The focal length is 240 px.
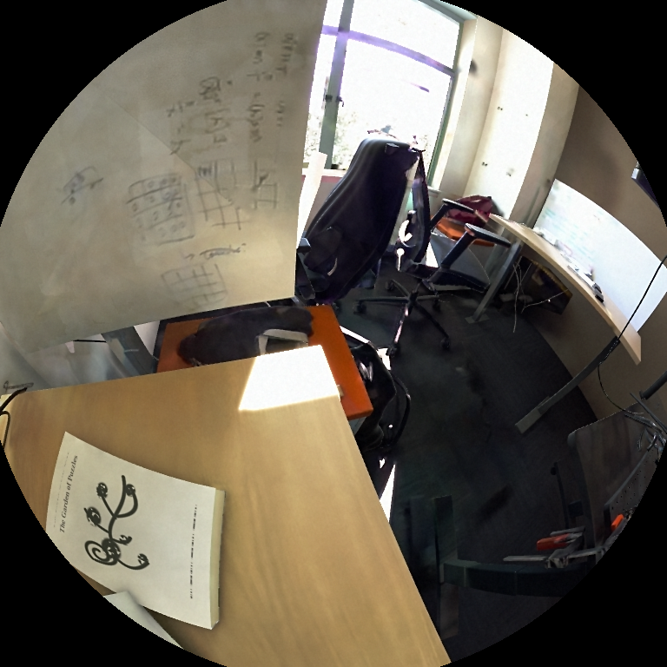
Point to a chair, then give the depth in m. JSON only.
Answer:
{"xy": [353, 257], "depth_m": 0.828}

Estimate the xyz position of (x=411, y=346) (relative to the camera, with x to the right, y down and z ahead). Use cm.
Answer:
(49.9, 8.6, 149.3)

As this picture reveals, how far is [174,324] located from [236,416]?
568 millimetres

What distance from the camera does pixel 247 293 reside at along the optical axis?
0.40 meters

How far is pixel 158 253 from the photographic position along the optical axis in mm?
280

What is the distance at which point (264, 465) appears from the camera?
0.23 metres

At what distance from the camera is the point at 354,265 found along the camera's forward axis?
829 millimetres

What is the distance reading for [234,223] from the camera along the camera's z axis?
0.30 metres

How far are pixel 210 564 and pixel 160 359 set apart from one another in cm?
59.3

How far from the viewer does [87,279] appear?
0.24 meters

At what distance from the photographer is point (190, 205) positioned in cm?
25.5

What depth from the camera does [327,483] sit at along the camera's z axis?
22.2 cm

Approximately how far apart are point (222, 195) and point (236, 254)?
0.323 ft

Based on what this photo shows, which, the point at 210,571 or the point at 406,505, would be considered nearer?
the point at 210,571

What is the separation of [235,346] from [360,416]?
1.202 feet

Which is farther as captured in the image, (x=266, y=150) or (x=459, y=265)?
(x=459, y=265)

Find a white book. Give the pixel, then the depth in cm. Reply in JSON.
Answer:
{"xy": [174, 541], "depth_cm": 12.5}

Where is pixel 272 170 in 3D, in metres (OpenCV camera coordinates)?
(-0.082, -0.218, 0.265)

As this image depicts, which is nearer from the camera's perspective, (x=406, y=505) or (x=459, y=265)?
(x=406, y=505)
